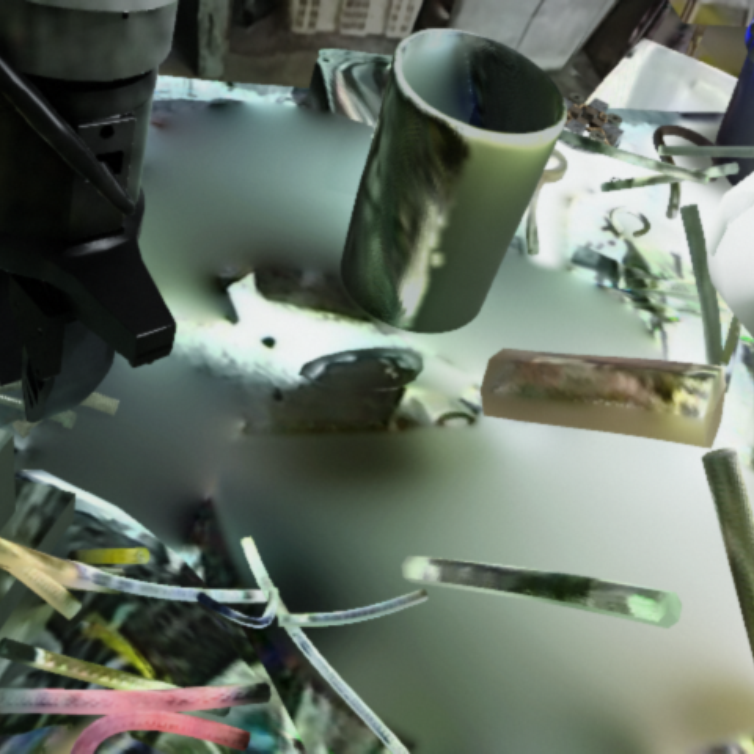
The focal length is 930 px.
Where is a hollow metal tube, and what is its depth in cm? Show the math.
Position in the image: (417, 222)
Endpoints: (414, 332), (492, 39)
Size in the image = √((492 − 414)² + (332 − 39)²) = 303 px
Real size ≈ 15.8 cm
Depth = focal length × real size ÷ size in the image = 930 × 15.8 ÷ 303 = 48.5 cm
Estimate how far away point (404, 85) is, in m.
0.43
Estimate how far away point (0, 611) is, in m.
0.32
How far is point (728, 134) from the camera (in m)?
0.69
